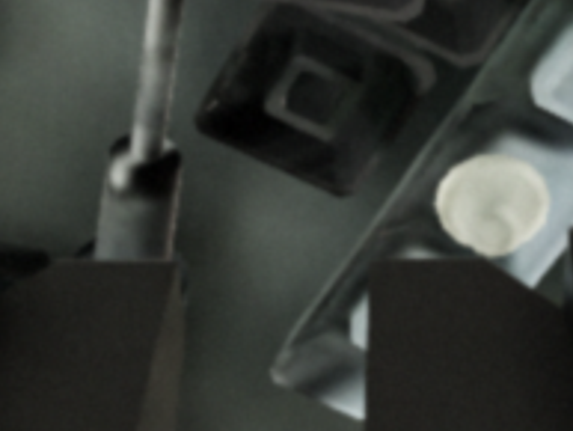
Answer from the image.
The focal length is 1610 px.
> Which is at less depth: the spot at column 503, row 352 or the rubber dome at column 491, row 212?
the spot at column 503, row 352
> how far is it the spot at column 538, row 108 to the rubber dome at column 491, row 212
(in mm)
12 millimetres
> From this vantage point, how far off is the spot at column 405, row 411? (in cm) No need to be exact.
10 centimetres
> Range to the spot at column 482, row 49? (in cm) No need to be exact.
14 centimetres
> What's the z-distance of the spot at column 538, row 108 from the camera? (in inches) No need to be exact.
6 inches
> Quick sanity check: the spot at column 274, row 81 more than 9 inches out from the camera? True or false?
false
